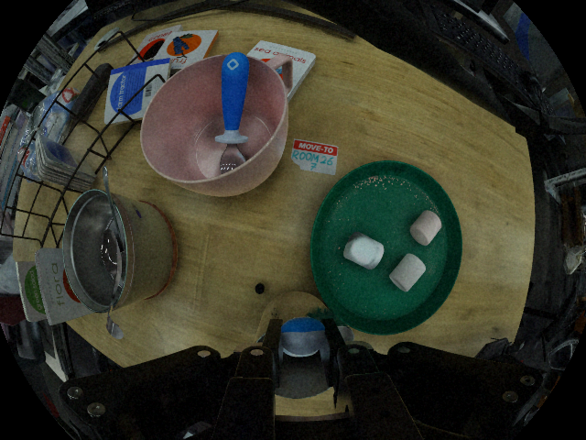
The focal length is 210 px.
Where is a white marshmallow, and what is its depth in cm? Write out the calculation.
Position in the image: (357, 247)
Edges: (357, 263), (370, 238)
Size in the image = √((370 − 357)² + (263 − 238)²) = 28 px
Real size ≈ 2.7 cm
Depth = focal length × real size ÷ size in the image = 210 × 2.7 ÷ 28 = 20.2 cm
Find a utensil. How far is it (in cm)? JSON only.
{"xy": [295, 344], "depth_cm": 8.5}
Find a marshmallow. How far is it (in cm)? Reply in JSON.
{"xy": [399, 275], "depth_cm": 18.8}
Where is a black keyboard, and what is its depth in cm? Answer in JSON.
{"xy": [447, 37], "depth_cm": 18.5}
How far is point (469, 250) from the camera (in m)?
0.218
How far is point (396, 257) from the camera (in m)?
0.212
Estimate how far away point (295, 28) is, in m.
0.252
